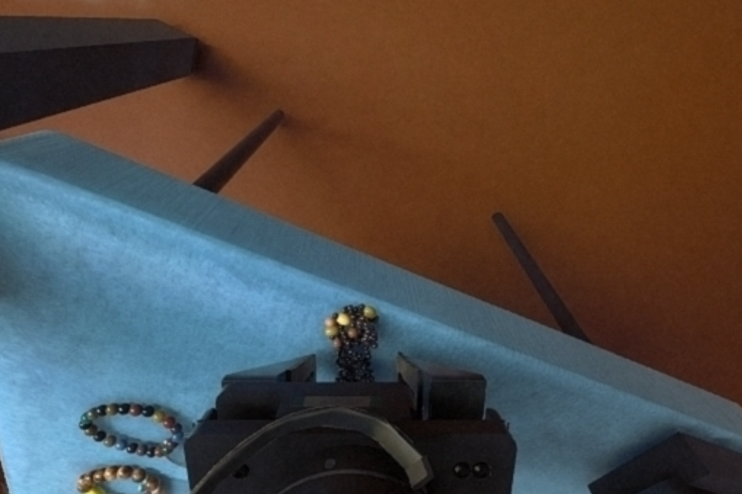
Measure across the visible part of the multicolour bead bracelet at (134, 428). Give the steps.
Actual size: about 7.0 cm
Edge pixels: (80, 419), (183, 436)
Apparent size = sqrt((183 - 80)^2 + (436 - 419)^2) = 104 px
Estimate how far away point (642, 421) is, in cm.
24.8
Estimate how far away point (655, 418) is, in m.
0.246
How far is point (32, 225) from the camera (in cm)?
17.2
